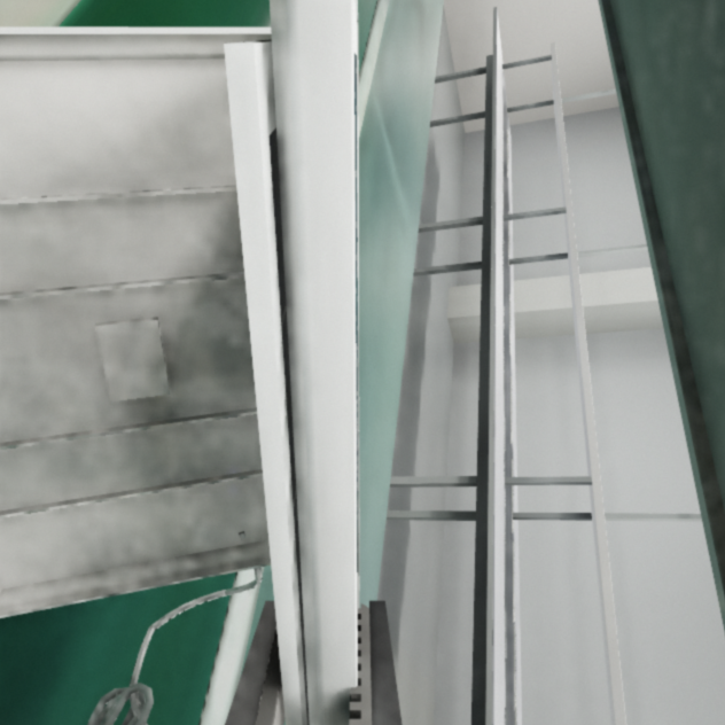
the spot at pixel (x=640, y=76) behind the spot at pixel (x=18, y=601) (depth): 60.3 centimeters
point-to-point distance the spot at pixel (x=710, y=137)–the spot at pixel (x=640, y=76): 40.4 centimeters
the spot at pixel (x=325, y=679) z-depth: 11.4 centimeters
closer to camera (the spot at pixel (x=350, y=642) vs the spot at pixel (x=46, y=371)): the spot at pixel (x=350, y=642)
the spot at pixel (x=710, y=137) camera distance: 53.9 centimeters
